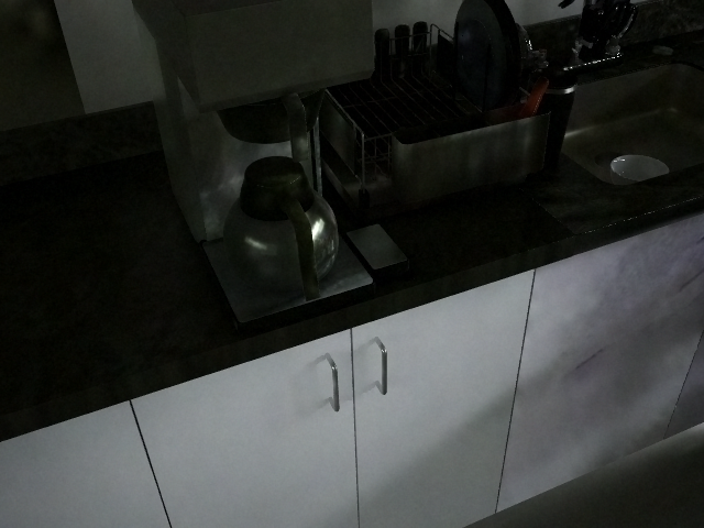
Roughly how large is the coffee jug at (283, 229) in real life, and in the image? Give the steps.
True size ≈ 18.1 cm
Opposite edges: (260, 290), (305, 174)
Size in the image = sqrt((305 - 260)^2 + (290 - 174)^2) = 124 px
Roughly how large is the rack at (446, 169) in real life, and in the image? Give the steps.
True size ≈ 27.4 cm
Opposite edges: (391, 168), (547, 134)
Size in the image = sqrt((547 - 391)^2 + (168 - 134)^2) = 160 px
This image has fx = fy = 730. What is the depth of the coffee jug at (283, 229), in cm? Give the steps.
Depth = focal length * true size / size in the image = 730 * 18.1 / 124 = 106.6 cm
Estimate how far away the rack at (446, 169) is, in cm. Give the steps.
Depth = focal length * true size / size in the image = 730 * 27.4 / 160 = 125.0 cm
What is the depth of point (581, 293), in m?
1.306
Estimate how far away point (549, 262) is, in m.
1.204
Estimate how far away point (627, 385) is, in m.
1.568
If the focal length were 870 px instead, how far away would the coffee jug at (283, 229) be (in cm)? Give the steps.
Depth = focal length * true size / size in the image = 870 * 18.1 / 124 = 127.0 cm
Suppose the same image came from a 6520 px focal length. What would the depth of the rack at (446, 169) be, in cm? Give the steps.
Depth = focal length * true size / size in the image = 6520 * 27.4 / 160 = 1116.5 cm
